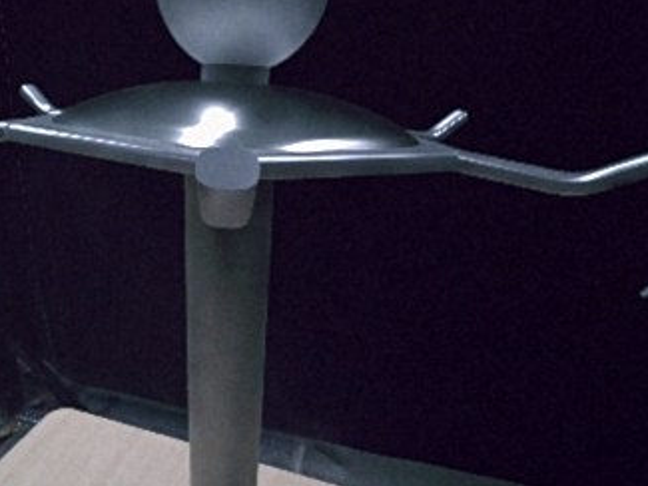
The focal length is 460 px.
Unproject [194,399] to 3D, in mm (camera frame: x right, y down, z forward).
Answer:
(-32, 38, 106)

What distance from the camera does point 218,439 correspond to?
0.11 m

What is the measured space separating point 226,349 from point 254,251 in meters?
0.02

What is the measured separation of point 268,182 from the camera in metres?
0.10

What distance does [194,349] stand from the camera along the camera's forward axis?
0.334 ft

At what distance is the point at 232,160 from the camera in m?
0.03

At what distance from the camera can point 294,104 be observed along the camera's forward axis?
7.6 centimetres

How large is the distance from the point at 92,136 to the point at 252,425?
0.08 metres

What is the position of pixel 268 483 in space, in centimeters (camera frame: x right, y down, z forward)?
(-6.5, 27.2, 50.7)

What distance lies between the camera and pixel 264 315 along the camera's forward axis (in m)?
0.10

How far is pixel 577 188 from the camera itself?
7.8cm

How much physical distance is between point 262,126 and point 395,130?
26 millimetres

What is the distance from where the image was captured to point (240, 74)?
0.09 metres

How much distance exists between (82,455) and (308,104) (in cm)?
56.6

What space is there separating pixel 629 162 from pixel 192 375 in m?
0.09

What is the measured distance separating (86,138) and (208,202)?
4.0 centimetres

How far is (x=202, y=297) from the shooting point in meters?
0.10

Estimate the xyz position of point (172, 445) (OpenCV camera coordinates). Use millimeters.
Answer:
(-188, 250, 529)
